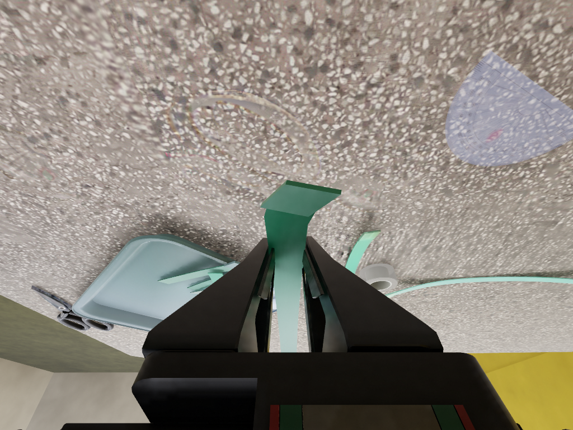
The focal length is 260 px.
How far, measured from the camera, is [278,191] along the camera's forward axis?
0.081 m

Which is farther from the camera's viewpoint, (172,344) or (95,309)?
(95,309)

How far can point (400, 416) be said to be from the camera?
4.4 centimetres

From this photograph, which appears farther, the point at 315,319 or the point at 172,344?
the point at 315,319

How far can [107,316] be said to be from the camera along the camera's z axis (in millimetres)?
399

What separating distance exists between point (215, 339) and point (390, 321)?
0.132ft

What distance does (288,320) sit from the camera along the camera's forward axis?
0.205 meters

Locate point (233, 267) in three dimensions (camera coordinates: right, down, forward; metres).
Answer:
(-0.055, 0.054, 0.273)

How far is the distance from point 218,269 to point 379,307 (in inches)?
9.34

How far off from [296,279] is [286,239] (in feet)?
0.142

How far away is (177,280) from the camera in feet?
1.074

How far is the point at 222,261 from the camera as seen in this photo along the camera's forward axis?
0.264 m

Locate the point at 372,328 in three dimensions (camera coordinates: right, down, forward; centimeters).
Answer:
(1.9, 2.5, 5.9)

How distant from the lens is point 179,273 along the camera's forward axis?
0.322m

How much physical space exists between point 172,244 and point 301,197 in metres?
0.233

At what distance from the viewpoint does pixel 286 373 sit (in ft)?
0.165

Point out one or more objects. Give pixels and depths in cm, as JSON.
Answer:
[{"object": "translucent protractor", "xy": [512, 120], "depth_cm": 16.7}, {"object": "light green strip", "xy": [452, 281], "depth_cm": 34.1}, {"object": "dark scissors", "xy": [63, 318], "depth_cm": 42.0}]
